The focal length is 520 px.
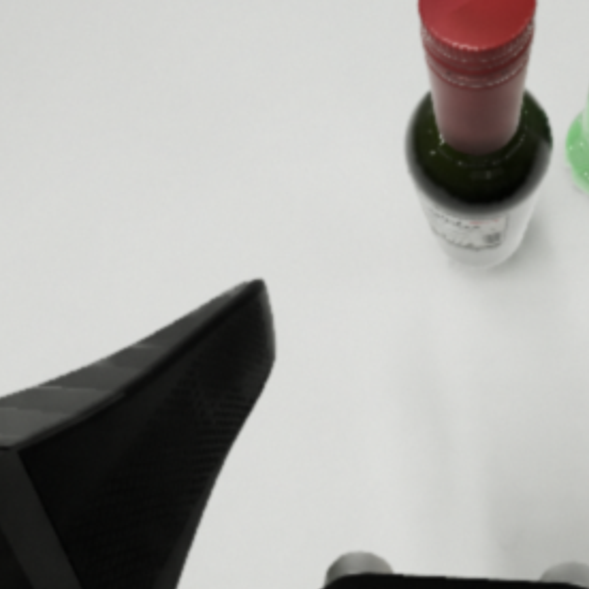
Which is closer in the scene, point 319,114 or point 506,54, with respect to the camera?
point 506,54

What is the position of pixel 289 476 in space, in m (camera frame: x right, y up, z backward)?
(0.006, -0.108, -0.357)

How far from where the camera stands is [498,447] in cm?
31.4

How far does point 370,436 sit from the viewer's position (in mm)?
342

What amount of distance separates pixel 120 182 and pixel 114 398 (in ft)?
1.190

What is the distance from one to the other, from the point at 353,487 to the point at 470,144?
246 millimetres

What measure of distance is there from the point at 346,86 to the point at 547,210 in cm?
17.3

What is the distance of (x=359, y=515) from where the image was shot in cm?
34.0

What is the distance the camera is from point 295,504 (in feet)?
1.162

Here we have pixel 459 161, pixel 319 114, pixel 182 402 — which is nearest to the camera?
pixel 182 402

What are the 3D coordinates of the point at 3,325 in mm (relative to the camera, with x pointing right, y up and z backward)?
(-184, -13, -439)

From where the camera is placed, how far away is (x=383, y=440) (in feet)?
1.112

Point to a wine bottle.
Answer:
(491, 150)

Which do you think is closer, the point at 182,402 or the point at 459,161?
the point at 182,402

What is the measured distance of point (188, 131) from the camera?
16.20 inches

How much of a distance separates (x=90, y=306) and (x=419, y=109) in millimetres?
299

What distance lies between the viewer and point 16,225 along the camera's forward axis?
0.448 metres

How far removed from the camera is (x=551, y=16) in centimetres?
32.4
